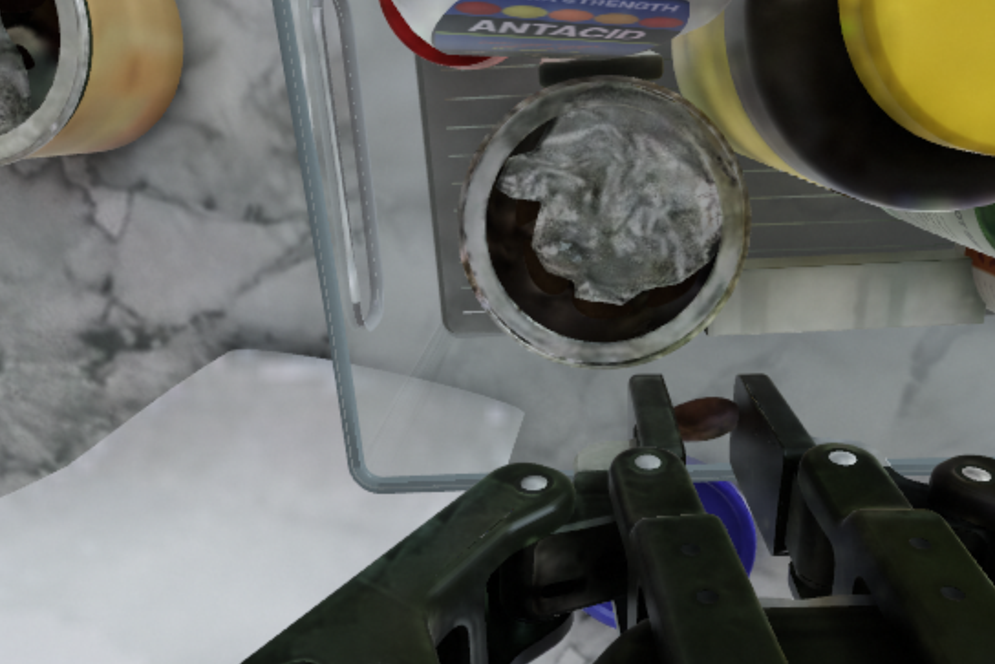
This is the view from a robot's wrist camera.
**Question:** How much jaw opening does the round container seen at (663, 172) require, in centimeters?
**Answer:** 8.6 cm.

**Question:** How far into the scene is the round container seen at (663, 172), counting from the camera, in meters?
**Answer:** 0.234 m.

